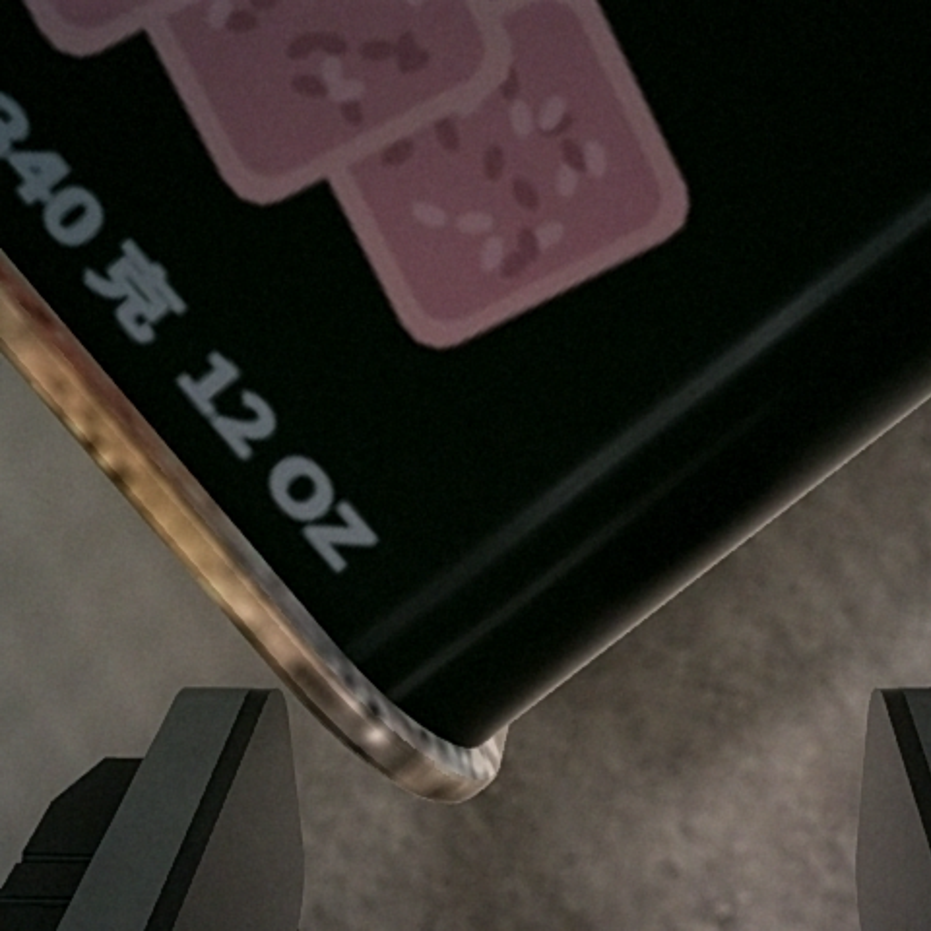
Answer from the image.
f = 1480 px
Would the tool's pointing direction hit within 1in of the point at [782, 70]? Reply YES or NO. NO.
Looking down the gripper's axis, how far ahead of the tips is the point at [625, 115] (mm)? 6
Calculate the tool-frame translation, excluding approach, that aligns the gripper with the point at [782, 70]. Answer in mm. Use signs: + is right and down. [13, -54]
